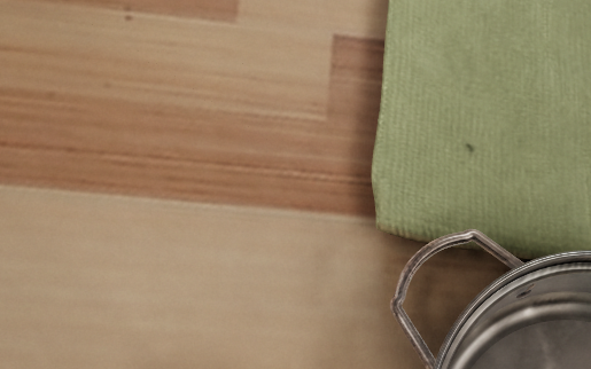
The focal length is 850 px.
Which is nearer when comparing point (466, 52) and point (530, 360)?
point (530, 360)

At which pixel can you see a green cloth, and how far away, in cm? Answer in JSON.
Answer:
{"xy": [558, 63], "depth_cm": 26.1}

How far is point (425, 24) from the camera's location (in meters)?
0.264

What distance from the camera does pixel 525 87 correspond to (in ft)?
0.847

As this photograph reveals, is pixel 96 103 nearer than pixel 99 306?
No

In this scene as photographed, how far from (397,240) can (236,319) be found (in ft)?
0.170

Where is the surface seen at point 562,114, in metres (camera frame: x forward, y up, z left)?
(0.255, 0.022, -0.083)

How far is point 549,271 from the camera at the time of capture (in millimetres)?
218

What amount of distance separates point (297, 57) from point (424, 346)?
0.341 ft

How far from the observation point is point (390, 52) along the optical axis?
26.0 cm

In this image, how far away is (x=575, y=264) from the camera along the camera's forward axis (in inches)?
8.60

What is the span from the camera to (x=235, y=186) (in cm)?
25.4

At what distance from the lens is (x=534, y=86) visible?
0.258 metres

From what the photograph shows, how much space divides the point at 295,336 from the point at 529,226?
0.075 metres

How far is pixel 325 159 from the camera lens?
257 mm

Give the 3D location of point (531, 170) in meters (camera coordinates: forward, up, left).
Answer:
(0.249, 0.004, -0.071)

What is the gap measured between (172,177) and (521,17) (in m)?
0.121

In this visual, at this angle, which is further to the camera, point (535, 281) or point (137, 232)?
point (137, 232)
